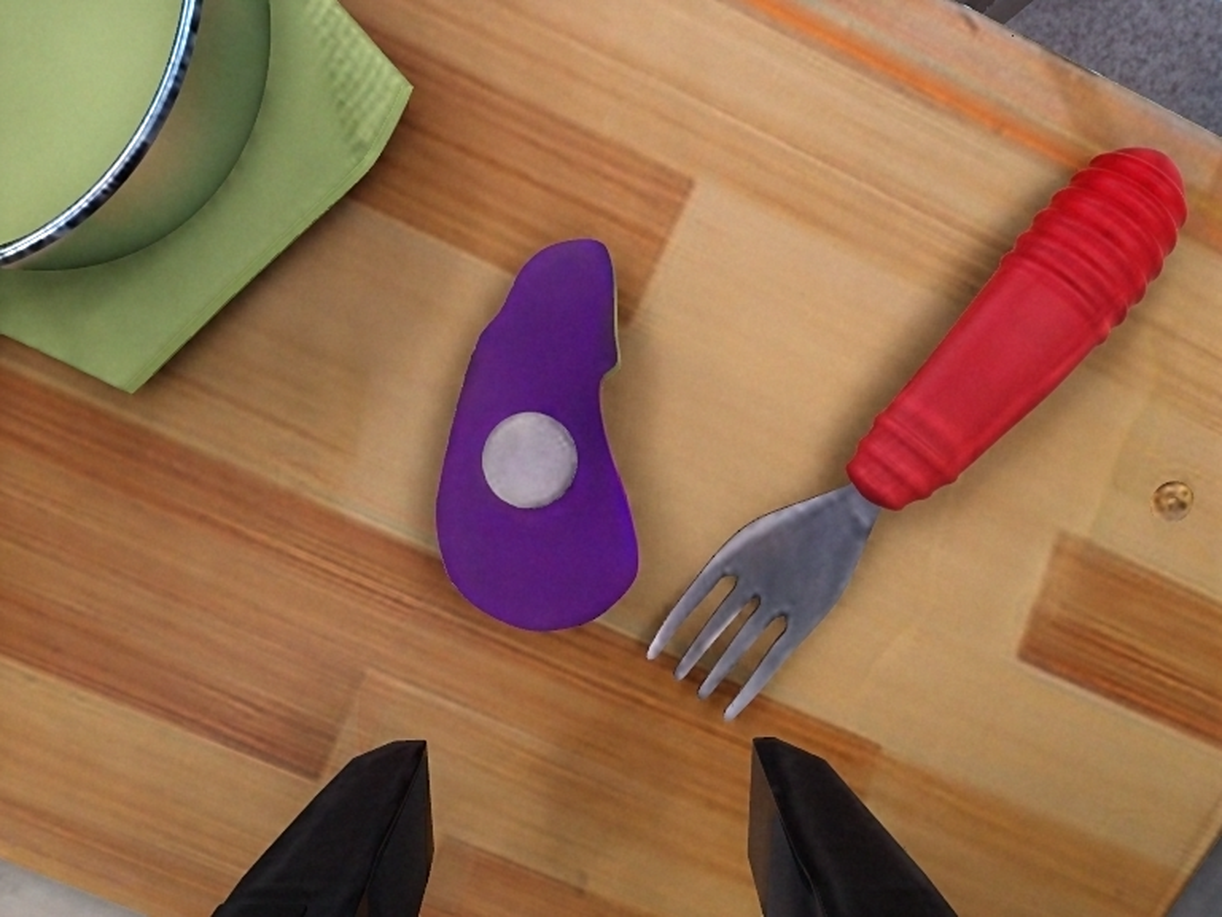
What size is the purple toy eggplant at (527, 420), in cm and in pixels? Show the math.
Physical size ≈ 6.3 cm
Endpoints: (515, 277), (545, 632)
Apparent size = √((545 - 515)² + (632 - 277)²) = 356 px
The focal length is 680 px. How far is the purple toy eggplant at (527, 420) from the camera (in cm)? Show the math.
Depth = focal length × physical size / apparent size = 680 × 6.3 / 356 = 12.0 cm
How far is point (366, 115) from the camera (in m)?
0.116
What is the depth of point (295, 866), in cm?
8.5
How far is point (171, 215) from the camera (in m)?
0.112
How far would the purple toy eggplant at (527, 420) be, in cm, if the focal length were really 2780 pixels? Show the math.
Depth = focal length × physical size / apparent size = 2780 × 6.3 / 356 = 49.2 cm
